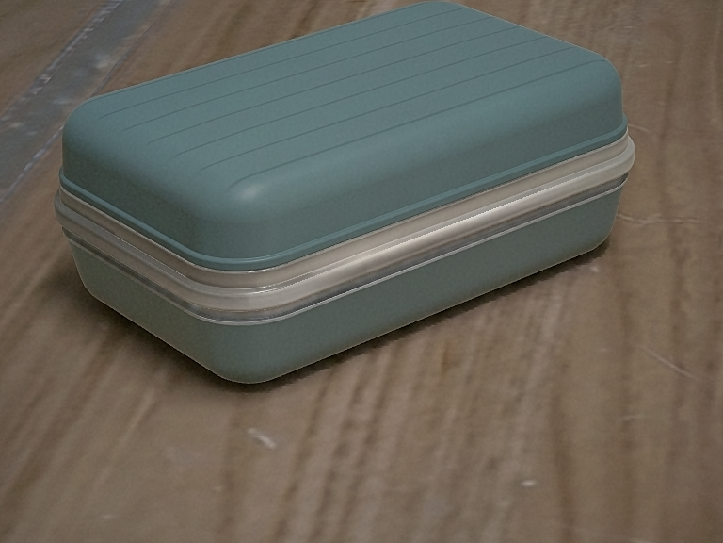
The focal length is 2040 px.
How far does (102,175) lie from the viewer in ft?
1.417

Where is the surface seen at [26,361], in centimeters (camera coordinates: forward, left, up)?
(44.0, 7.2, -1.9)

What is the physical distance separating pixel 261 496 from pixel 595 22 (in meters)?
0.279

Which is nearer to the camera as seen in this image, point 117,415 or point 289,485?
point 289,485

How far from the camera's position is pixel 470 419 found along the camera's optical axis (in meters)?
0.412

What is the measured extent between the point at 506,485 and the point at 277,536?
0.046 meters

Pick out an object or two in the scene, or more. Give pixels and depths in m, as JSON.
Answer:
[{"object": "teal case", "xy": [197, 320], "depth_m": 0.416}]

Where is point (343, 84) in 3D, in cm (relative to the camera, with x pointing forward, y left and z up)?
(44.8, 0.4, 4.1)

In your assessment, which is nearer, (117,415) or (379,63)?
(117,415)

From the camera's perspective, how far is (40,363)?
17.27 inches

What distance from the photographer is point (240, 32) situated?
0.626 m

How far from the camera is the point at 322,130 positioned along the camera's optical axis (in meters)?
0.425

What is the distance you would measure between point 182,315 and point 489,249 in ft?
0.233

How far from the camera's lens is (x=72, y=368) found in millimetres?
436

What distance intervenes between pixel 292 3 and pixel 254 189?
25.5 centimetres

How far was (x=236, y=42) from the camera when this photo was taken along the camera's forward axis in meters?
0.618

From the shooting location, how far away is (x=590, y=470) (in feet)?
1.288

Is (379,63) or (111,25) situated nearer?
(379,63)
